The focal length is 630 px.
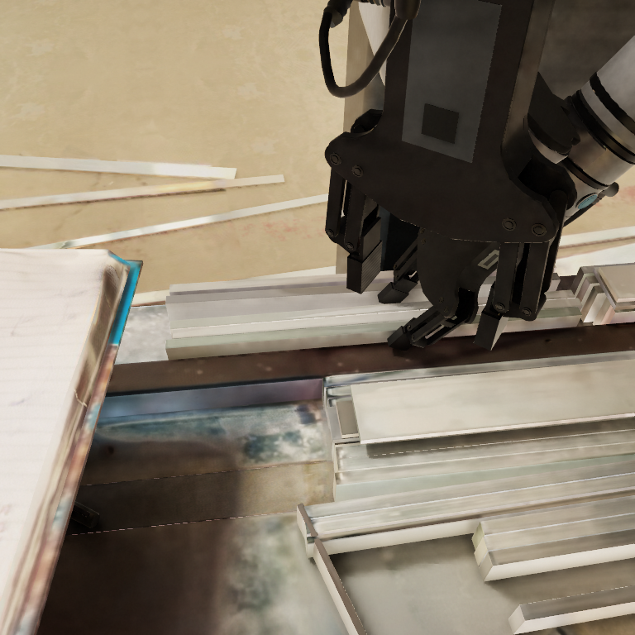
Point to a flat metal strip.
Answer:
(498, 407)

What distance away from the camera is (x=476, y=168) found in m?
0.208

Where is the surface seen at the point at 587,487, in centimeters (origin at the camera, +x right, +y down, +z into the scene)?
(18.7, 11.8, 43.5)

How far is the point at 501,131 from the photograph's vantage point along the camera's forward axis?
0.637 feet

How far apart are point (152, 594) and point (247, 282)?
0.843 ft

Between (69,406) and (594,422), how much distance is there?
36.7cm

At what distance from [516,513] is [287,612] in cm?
16.5

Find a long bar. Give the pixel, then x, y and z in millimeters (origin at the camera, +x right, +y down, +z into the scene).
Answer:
(604,472), at (203, 109, 442)

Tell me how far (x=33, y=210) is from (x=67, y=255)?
167.3 cm

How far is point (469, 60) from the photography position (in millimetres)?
185

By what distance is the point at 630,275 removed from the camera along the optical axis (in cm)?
54.5

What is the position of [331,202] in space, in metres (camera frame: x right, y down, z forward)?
(0.006, -0.048, 0.260)

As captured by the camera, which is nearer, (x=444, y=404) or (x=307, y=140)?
(x=444, y=404)

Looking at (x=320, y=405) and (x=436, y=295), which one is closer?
(x=436, y=295)

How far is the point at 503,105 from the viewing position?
0.618ft

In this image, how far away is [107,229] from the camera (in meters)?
1.850

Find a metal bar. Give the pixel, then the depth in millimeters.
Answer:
[320, 551], 402 millimeters

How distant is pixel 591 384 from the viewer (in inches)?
18.66

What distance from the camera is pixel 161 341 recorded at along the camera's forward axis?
553mm

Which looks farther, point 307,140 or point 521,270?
point 307,140
